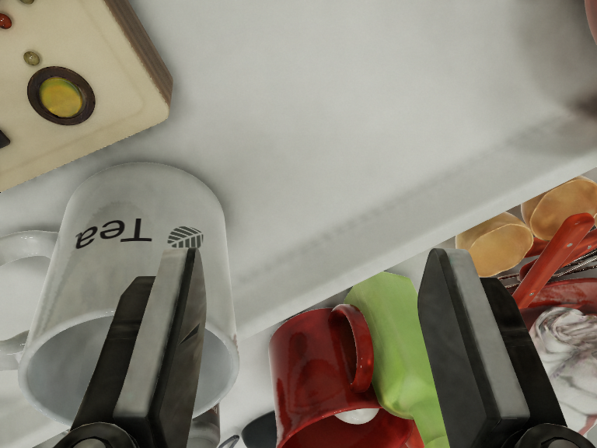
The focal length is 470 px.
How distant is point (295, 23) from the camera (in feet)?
0.678

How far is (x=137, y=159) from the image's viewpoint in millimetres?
233

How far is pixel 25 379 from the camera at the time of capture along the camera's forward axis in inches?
6.83

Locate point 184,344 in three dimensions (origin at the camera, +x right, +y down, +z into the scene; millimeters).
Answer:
(-20, 21, 82)

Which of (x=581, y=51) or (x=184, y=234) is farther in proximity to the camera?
(x=581, y=51)

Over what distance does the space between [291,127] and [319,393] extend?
0.521ft

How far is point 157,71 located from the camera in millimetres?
190

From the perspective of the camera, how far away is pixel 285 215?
0.895 feet

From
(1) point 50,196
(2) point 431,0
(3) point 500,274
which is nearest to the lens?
(2) point 431,0

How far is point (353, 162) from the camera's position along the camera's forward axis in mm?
258

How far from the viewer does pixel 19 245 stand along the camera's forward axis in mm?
231

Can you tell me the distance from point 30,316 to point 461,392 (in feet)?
0.919

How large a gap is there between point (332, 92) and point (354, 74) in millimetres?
14

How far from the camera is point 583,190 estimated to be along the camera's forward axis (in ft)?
0.943

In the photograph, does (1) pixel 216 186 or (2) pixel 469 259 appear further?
(1) pixel 216 186

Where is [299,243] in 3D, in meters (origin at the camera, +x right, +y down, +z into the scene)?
(0.001, 0.012, 0.288)

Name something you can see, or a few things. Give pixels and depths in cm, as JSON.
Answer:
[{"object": "red-handled knife", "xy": [572, 230], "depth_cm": 26.6}]

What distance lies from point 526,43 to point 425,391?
0.613ft
